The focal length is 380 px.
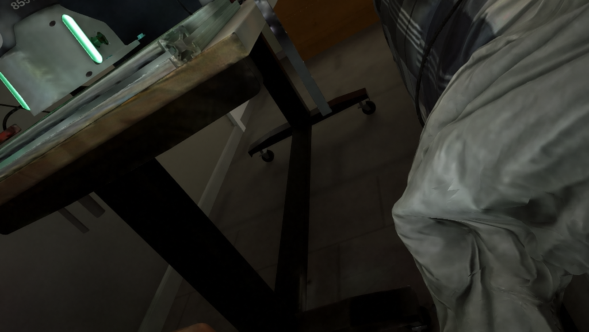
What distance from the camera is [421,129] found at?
55.68 inches

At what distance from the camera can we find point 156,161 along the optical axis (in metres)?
0.63

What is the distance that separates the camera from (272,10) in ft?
1.90

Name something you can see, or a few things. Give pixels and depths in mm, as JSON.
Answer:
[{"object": "black cord", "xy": [454, 7], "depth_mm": 414}]

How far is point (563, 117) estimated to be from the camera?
18.4 centimetres

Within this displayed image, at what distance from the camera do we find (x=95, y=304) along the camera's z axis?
3.827ft

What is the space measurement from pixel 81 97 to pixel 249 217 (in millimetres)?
1123

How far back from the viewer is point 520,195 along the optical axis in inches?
8.96

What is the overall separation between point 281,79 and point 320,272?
0.84 metres

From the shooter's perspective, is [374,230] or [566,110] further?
[374,230]

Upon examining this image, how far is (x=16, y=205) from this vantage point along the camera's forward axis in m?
0.64

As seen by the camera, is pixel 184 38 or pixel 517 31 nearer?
pixel 517 31

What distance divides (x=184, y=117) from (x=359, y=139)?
3.785ft

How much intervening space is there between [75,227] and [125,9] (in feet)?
2.45

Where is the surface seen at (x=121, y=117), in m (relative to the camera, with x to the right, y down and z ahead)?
(-0.239, -0.066, 0.527)

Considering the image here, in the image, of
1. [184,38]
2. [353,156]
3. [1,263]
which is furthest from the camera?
[353,156]

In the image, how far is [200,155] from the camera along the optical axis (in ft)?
6.46

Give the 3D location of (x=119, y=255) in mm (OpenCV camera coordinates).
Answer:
(-599, 305, 1311)
